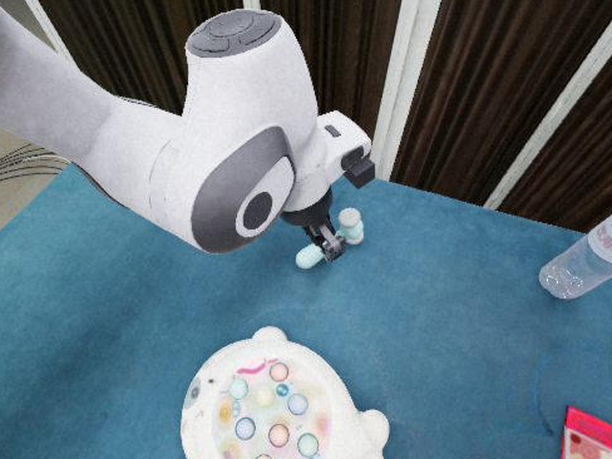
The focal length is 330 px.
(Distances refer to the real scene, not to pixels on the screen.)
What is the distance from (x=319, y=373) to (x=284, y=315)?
0.392 ft

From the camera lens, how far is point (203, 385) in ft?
1.331

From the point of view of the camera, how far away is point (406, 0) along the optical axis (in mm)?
663

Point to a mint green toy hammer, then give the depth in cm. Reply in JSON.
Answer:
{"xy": [349, 220], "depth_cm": 51.8}

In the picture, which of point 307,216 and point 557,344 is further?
point 557,344

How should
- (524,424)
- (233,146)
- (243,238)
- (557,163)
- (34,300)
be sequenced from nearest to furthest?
(233,146) → (243,238) → (524,424) → (34,300) → (557,163)

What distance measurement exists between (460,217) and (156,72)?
37.09 inches

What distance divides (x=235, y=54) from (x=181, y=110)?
3.344ft

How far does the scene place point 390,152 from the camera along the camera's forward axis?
93.5cm

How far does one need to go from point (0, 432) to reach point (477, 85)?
112.1 cm

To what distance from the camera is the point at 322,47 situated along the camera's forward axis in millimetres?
883

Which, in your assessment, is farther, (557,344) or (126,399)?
(557,344)

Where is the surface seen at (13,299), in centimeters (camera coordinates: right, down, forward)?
(-50.2, 12.0, 52.1)

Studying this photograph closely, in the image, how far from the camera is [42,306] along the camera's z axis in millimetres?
512

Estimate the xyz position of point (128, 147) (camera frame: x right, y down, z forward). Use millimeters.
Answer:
(-139, -63, 254)

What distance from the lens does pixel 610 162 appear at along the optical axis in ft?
3.110

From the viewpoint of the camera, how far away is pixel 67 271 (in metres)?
0.552

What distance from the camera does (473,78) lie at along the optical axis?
0.827 metres
